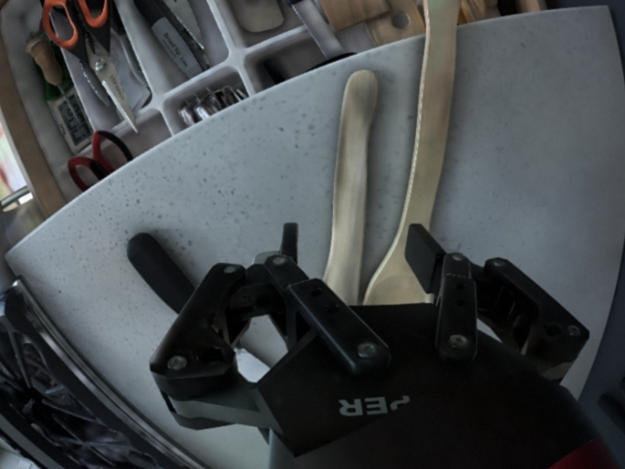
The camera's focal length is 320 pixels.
How much farther than point (499, 39) is the orange handled scissors at pixel (100, 65) from the camera?
[A] 23.2 centimetres [B] 16.5 centimetres [C] 11.7 centimetres [D] 8.3 centimetres
-> D
How long would a straight line from the orange handled scissors at pixel (100, 65) to point (59, 337) be?
[A] 31.4 centimetres [B] 15.6 centimetres
-> A
ok so the wooden utensil at pixel (360, 116) and point (59, 337), which one is further away from the camera in this shot
[A] point (59, 337) [B] the wooden utensil at pixel (360, 116)
-> A
Point (431, 321) closer than 20 centimetres to the lens?
[A] Yes [B] No
-> A
